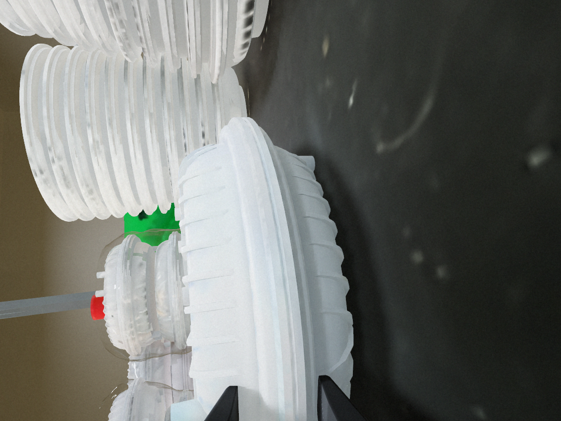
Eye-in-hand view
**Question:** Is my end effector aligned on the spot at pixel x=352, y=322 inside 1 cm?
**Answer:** no

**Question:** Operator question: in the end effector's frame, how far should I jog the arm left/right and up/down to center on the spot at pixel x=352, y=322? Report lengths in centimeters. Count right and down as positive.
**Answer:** (2.6, -1.3)

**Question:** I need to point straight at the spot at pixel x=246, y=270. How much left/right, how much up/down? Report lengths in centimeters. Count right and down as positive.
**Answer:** (-0.9, -3.7)

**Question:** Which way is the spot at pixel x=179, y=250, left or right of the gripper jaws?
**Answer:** left

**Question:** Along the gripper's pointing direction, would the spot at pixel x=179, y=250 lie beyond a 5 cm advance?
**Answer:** yes

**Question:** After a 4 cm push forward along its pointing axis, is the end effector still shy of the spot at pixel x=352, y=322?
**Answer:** no

